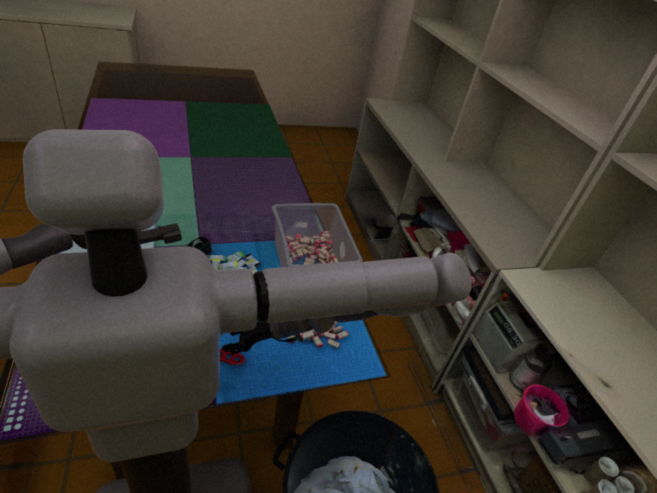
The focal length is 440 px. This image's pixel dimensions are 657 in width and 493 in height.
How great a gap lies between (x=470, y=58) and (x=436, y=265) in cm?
159.9

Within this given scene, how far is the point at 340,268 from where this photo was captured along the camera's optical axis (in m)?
0.727

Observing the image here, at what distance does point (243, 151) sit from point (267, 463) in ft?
4.369

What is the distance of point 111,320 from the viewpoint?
0.568 meters

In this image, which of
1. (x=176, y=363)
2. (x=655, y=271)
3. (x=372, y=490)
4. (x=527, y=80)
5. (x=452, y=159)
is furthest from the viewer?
(x=452, y=159)

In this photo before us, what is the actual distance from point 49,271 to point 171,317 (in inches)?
7.51

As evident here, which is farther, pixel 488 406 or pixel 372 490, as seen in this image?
pixel 488 406

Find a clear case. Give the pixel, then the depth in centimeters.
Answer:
(469,384), 186.4 centimeters

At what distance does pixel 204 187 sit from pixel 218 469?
102.3 centimetres

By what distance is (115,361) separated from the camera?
1.878ft

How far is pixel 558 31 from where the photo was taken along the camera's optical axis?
1843mm

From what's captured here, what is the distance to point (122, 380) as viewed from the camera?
1.968 feet

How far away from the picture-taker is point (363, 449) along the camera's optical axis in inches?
57.65

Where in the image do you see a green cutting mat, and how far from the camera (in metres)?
[257,139], 2.121 metres

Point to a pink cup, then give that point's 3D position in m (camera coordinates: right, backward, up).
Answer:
[541,402], at (0.737, -1.530, -0.541)

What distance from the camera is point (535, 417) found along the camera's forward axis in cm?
145.0

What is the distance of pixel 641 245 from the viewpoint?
1.548m

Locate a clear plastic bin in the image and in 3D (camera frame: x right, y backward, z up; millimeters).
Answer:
(294, 222), at (-117, -1522, 84)

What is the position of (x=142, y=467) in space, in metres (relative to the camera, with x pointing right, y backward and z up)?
(-0.351, -0.832, -0.417)

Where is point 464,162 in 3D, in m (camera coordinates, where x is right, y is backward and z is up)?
(0.708, -2.289, 0.437)

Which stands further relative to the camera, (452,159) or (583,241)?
(452,159)
